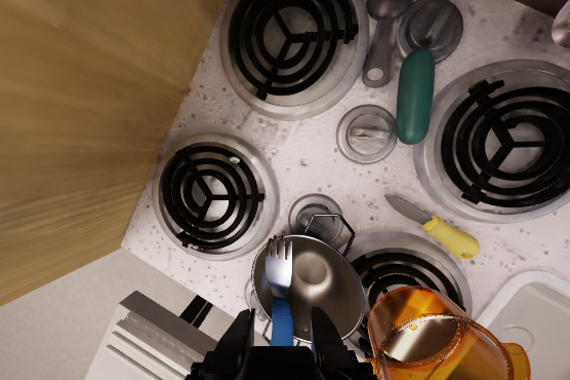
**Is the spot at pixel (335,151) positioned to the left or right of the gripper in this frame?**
The answer is right.

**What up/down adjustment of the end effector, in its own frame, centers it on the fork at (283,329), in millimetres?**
Shift 19 mm down.

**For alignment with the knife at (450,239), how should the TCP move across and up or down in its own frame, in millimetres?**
The gripper should go 140 mm right and 56 mm up.

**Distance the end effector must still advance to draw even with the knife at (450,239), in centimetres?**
It's 1.5 cm.

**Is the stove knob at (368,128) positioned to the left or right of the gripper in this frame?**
It's right for the stove knob at (368,128).

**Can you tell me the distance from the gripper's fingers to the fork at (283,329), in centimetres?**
I estimate 2.5 cm.

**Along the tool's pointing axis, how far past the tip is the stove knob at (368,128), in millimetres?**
12 mm ahead.

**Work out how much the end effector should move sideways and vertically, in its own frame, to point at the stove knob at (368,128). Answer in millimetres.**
To center the stove knob at (368,128) on the tool axis, the gripper moves 70 mm right and 148 mm up.

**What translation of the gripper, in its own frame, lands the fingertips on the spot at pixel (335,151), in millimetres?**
The TCP reaches the spot at pixel (335,151) after a tool-frame translation of 50 mm right, 132 mm up and 37 mm forward.

